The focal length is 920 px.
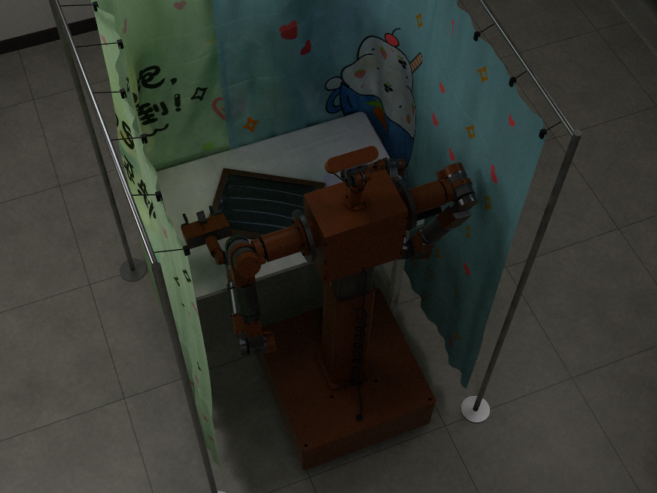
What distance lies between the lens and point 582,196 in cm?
447.6

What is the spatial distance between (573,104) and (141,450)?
9.121 feet

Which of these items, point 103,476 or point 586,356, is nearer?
point 103,476

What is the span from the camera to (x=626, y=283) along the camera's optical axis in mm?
4206

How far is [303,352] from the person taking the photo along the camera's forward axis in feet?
12.099

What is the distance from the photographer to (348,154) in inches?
103.80

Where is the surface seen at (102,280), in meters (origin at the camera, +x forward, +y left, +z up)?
(4.165, 1.023, -0.153)

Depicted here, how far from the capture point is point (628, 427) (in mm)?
3815

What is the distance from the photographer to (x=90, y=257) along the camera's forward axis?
13.889 ft

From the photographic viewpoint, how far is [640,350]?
4016mm

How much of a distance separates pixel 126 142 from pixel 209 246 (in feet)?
1.533

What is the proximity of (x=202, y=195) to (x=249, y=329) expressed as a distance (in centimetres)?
77.3

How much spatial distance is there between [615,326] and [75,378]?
2.359 metres

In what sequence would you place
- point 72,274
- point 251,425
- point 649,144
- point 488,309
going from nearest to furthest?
point 488,309 < point 251,425 < point 72,274 < point 649,144

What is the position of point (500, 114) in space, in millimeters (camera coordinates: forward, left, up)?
(2682, -500, 382)

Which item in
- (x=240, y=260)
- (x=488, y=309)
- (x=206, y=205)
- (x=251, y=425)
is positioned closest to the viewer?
(x=240, y=260)

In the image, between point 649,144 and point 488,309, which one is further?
point 649,144

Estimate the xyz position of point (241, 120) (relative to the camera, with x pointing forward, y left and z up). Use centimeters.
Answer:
(354.1, 33.2, 48.5)

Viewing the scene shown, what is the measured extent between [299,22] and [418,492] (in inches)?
73.39

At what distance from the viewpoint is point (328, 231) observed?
2693mm

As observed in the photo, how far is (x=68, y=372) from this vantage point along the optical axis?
153.85 inches

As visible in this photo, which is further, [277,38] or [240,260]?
[277,38]

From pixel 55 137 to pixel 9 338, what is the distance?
3.742ft
